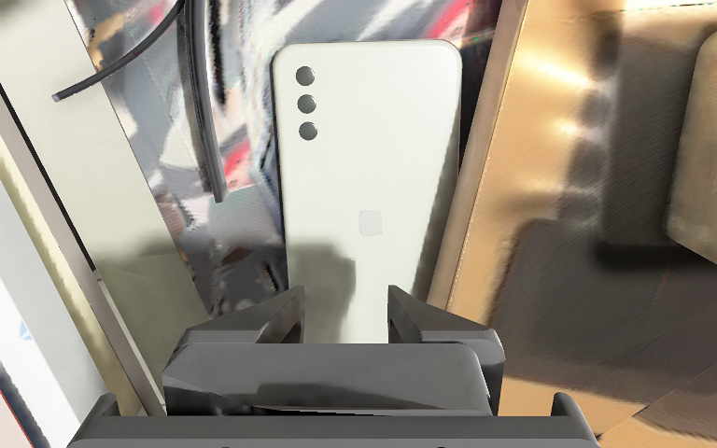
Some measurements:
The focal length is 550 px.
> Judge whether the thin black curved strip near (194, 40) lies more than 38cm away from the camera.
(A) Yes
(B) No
(B)
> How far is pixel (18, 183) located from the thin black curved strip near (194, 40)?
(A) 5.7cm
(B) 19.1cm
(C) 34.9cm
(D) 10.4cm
(D)
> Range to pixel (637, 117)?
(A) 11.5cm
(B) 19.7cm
(B)
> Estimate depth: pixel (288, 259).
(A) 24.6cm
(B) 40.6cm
(A)
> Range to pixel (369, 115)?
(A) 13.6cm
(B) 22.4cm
(B)
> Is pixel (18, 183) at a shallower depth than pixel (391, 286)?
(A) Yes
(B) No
(B)
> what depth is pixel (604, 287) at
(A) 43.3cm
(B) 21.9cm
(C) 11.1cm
(B)
